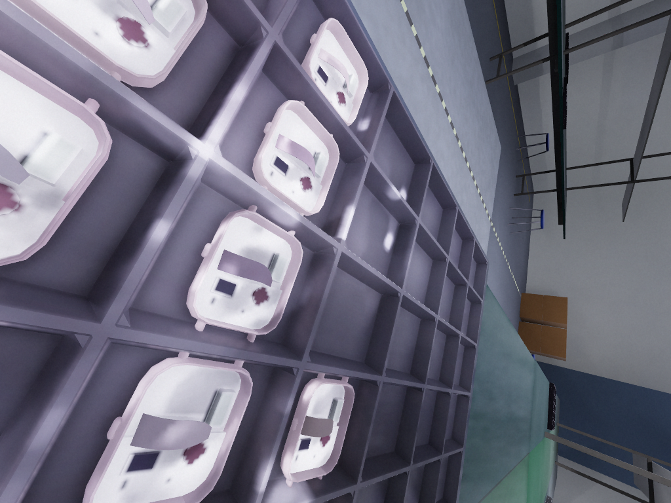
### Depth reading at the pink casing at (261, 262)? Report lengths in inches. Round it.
4

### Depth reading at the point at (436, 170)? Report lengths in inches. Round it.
9

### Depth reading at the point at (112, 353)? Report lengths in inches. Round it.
3

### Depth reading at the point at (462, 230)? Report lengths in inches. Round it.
12

